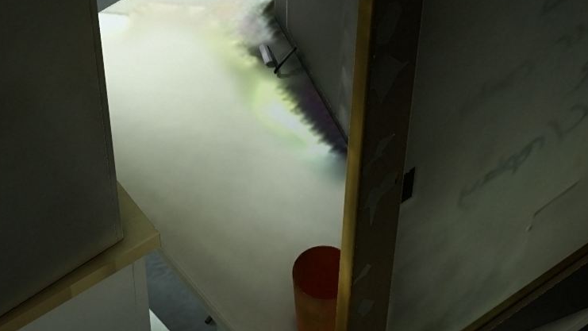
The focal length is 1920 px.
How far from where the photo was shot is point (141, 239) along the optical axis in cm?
223.5

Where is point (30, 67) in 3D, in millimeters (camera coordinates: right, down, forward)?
(-258, -96, 1876)

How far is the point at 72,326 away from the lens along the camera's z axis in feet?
7.600

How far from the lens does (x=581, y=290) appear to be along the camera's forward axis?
7.717 ft

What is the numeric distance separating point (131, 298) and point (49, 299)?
7.27 inches

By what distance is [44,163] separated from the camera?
6.599 feet

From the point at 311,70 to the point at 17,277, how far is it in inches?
22.64

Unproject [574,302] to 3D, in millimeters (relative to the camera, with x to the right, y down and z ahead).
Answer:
(346, 168, 2370)

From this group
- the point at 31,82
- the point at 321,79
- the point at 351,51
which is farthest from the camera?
the point at 321,79

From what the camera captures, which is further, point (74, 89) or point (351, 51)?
point (351, 51)

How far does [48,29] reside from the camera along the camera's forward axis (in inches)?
72.92

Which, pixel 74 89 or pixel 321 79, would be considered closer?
pixel 74 89

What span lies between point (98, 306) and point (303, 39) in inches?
18.19

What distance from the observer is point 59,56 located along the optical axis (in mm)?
1896

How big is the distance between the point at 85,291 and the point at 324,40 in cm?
44.9

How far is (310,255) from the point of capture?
2309mm

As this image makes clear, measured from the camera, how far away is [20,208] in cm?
204.1

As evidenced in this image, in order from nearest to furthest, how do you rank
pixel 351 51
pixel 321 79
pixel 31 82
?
1. pixel 31 82
2. pixel 351 51
3. pixel 321 79

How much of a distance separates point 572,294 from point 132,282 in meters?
0.537

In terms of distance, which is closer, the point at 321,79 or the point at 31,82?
the point at 31,82

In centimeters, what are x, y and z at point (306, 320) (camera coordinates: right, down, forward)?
(1.5, 18.7, 231.9)

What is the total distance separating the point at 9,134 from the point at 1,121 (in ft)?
0.088

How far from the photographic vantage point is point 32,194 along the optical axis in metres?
2.038
